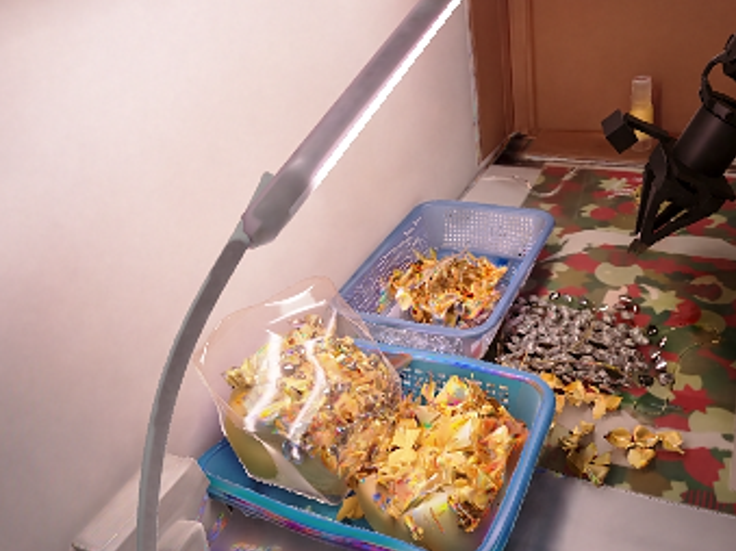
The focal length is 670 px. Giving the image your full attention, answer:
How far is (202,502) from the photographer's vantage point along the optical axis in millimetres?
564

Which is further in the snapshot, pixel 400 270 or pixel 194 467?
pixel 400 270

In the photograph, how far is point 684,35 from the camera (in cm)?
101.8

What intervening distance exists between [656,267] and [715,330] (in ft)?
0.440

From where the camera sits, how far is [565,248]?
0.894 metres

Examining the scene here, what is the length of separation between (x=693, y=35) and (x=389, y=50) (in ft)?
2.595

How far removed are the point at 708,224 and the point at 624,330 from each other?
27.3 cm

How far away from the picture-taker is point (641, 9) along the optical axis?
3.369 ft

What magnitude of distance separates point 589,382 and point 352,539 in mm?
311

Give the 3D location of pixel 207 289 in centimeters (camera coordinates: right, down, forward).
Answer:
(-8.3, 0.7, 36.2)

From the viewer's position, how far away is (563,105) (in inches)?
45.78

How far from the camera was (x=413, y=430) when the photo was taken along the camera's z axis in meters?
0.590

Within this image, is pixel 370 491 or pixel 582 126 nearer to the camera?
pixel 370 491

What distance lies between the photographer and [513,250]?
0.893m

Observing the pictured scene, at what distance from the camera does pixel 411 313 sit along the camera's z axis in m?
0.828

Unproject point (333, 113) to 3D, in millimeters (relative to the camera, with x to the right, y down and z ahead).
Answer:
(-20, -97, 410)

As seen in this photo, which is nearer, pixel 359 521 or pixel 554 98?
pixel 359 521
